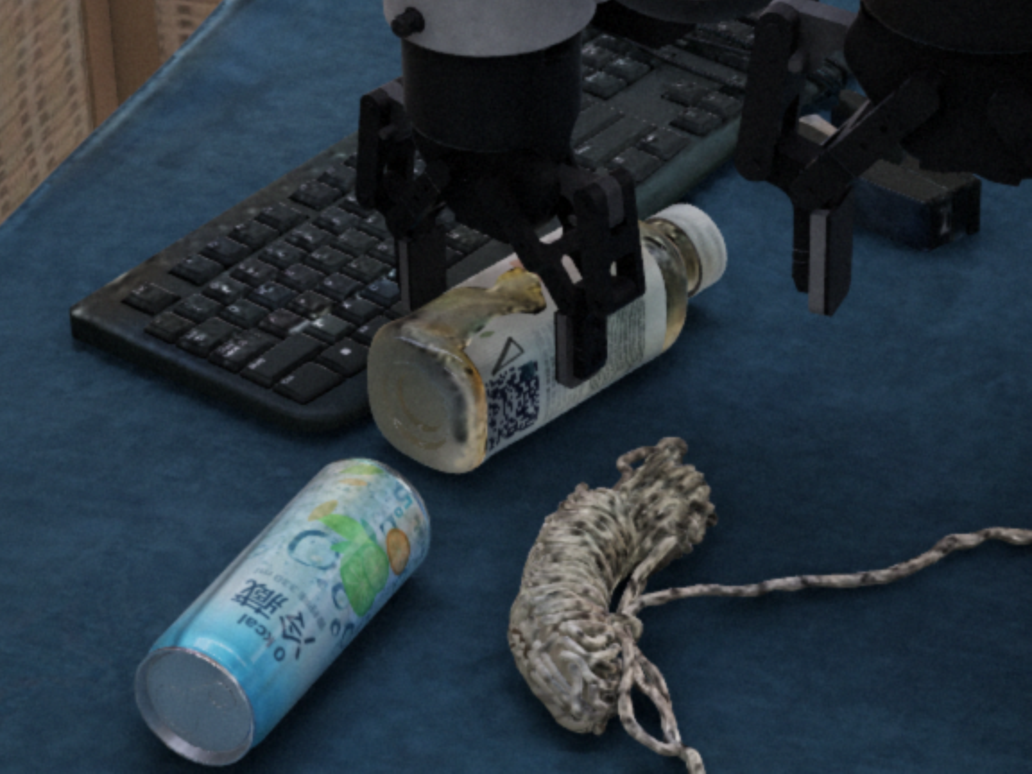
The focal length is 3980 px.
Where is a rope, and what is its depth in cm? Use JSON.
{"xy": [559, 579], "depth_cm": 158.1}
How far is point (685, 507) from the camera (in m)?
1.638
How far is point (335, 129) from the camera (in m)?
1.976
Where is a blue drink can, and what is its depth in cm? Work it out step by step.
Location: (246, 631)
Endpoints: (233, 561), (334, 659)
Size in the image = sqrt((334 - 233)^2 + (659 - 561)^2) = 141 px
True size: about 5.6 cm
Distance = focal length * true size / size in the image = 3980 * 5.6 / 141 = 158.1 cm
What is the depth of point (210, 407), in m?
1.765
